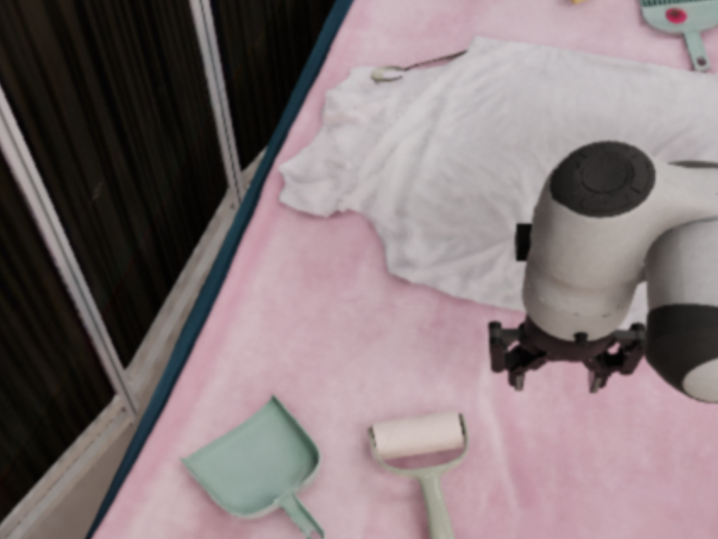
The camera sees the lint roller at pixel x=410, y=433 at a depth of 1.29 metres.
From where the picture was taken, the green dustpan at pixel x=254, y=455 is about 1.32 metres away.
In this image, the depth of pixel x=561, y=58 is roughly 1.65 metres.
